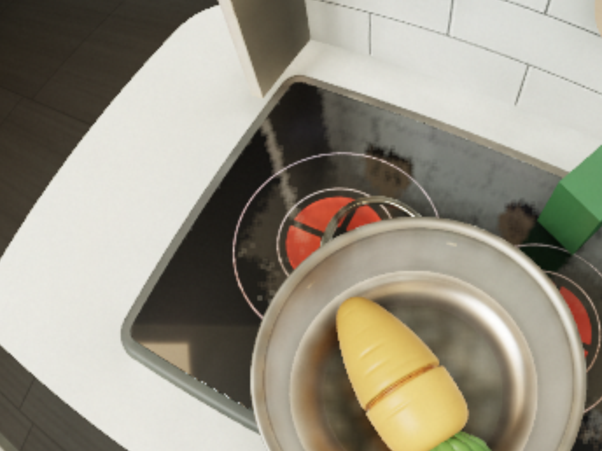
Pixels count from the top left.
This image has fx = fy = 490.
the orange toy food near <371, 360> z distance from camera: 18.1 centimetres
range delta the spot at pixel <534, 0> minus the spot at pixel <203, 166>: -8.1 centimetres
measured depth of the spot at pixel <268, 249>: 25.1 centimetres
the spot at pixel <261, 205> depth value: 26.3 centimetres
